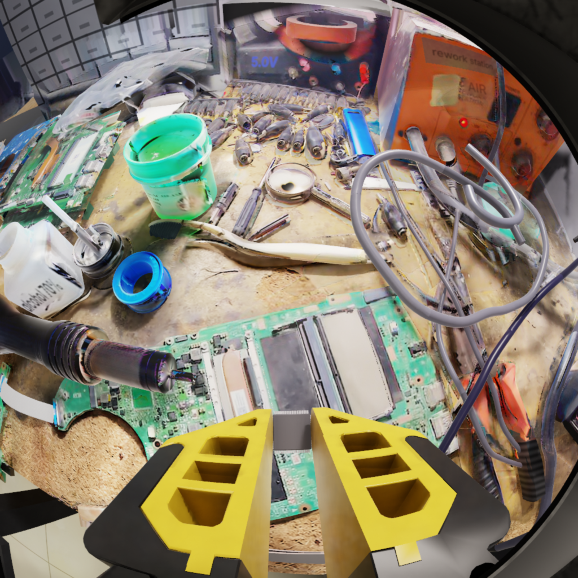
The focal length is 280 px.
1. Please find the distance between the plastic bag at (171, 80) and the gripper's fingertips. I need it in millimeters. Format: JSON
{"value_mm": 363}
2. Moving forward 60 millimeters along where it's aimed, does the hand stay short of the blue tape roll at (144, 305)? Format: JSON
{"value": true}
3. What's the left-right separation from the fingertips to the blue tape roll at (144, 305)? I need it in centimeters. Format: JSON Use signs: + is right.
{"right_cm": -9.6}
